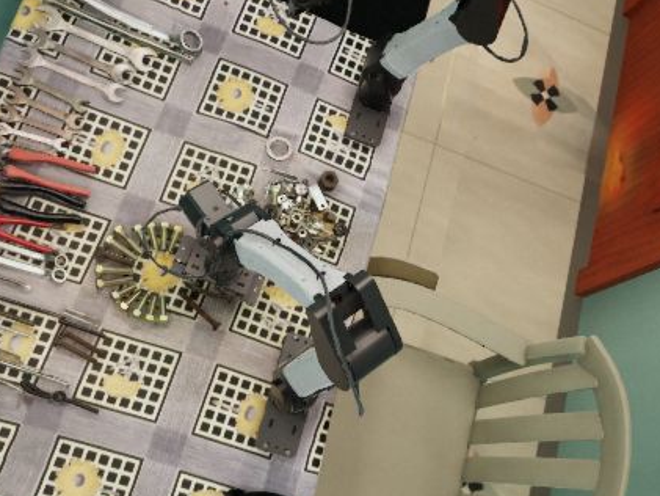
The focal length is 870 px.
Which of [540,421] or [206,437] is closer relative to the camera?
[206,437]

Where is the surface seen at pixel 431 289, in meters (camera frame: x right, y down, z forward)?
(0.198, 0.081, 1.688)

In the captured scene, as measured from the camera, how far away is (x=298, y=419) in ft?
4.67

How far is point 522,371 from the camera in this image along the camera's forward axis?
235.3 centimetres

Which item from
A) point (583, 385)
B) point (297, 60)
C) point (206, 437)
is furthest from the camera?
point (297, 60)

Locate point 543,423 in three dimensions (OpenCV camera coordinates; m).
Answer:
(0.396, 0.324, 1.607)

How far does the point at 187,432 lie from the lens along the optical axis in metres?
1.39

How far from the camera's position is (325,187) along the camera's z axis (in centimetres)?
155.3

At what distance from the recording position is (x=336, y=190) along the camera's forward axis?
1585 millimetres

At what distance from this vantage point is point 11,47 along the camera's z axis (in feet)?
4.85

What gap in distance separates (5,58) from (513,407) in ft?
5.01

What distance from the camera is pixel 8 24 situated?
1.85 meters

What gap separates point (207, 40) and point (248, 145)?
20.9 cm

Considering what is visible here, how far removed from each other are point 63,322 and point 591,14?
2.06 metres

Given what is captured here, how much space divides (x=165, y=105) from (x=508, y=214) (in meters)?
1.25

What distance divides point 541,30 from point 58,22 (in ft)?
5.43

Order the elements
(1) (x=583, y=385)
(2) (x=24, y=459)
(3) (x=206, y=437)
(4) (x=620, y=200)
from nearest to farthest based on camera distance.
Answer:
(2) (x=24, y=459), (3) (x=206, y=437), (1) (x=583, y=385), (4) (x=620, y=200)

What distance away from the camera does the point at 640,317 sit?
2168mm

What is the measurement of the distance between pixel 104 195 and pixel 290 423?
488 mm

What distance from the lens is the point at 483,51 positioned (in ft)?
8.54

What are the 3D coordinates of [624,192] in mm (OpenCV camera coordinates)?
(833, -157, 2455)

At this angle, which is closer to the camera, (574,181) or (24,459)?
(24,459)
